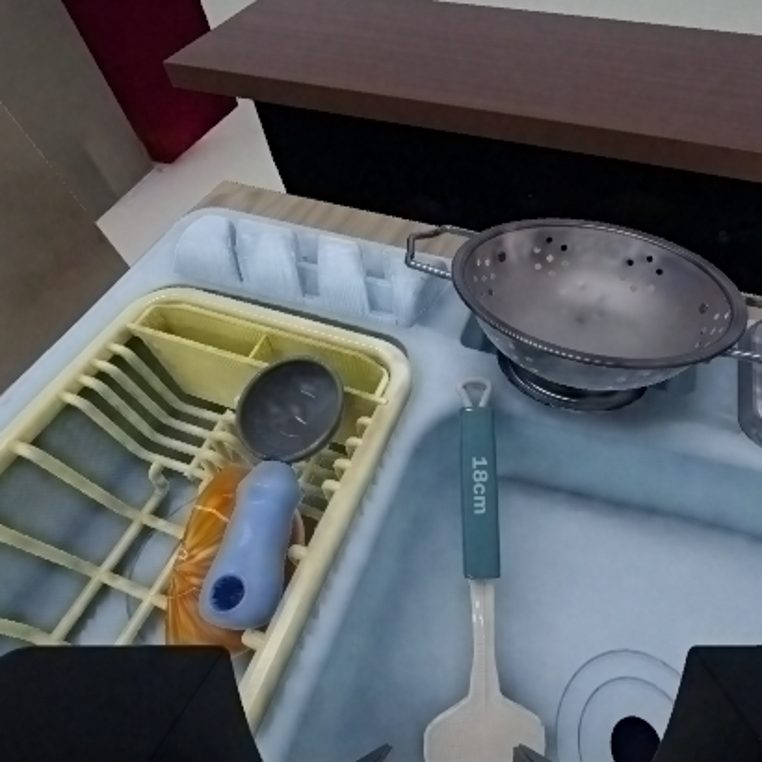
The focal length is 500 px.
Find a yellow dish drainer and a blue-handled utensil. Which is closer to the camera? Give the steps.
Yellow dish drainer: pixel (184, 322), depth ≈ 21.6 cm
Blue-handled utensil: pixel (315, 407), depth ≈ 18.4 cm
Comparison: 18.4 < 21.6
Closer to the camera: blue-handled utensil
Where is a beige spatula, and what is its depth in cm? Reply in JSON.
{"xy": [500, 725], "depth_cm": 16.5}
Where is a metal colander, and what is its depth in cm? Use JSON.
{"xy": [603, 324], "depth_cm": 20.6}
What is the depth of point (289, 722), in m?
0.132
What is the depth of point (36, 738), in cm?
3.3
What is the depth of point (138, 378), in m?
0.226
